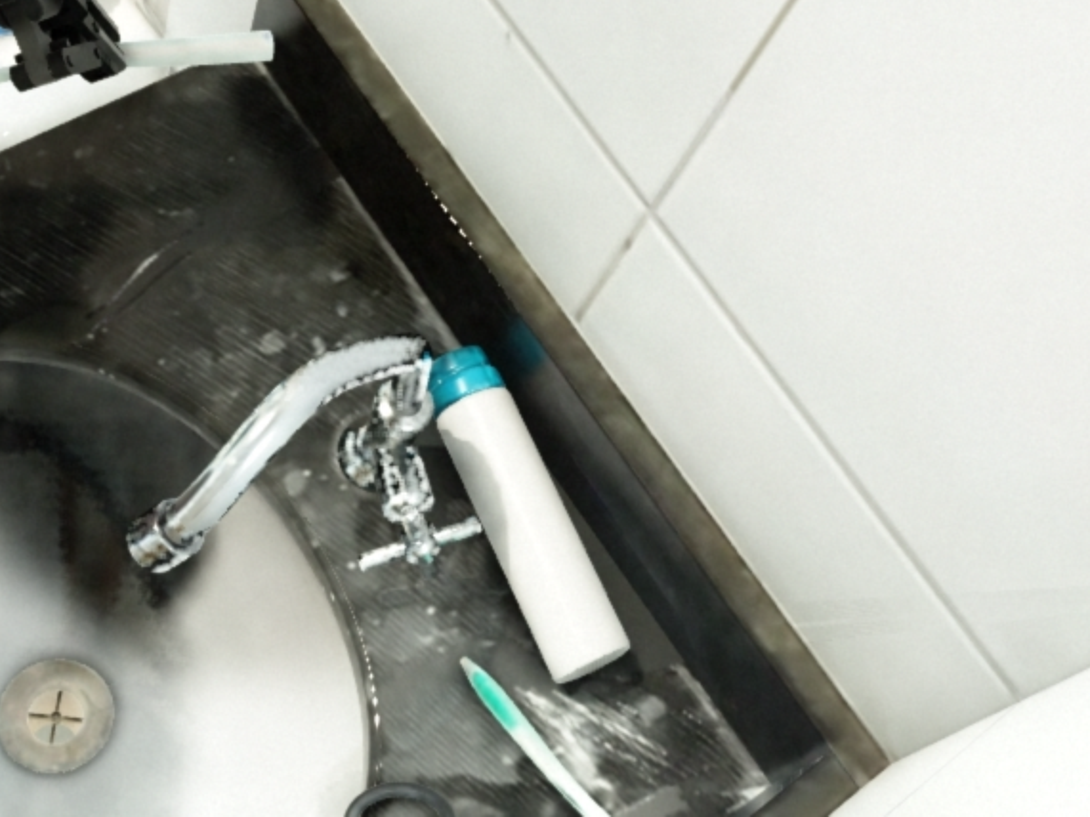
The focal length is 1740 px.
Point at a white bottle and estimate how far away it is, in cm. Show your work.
Location: (541, 531)
Opposite edges: (467, 397), (595, 669)
Size in the image = sqrt((595 - 467)^2 + (669 - 397)^2) = 301 px
Real size ≈ 14.5 cm
Distance from the camera = focal length * real size / size in the image = 1740 * 14.5 / 301 = 83.8 cm
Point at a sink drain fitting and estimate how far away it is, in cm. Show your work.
Location: (48, 680)
Opposite edges: (55, 659), (55, 773)
Size in the image = 773 - 659 = 114 px
Real size ≈ 5.7 cm
Distance from the camera = focal length * real size / size in the image = 1740 * 5.7 / 114 = 87.0 cm
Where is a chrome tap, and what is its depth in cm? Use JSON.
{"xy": [178, 531], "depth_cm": 61.6}
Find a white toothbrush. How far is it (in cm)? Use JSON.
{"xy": [168, 54], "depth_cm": 85.4}
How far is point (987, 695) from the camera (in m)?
0.711
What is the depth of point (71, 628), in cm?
90.8
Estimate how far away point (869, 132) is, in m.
0.622
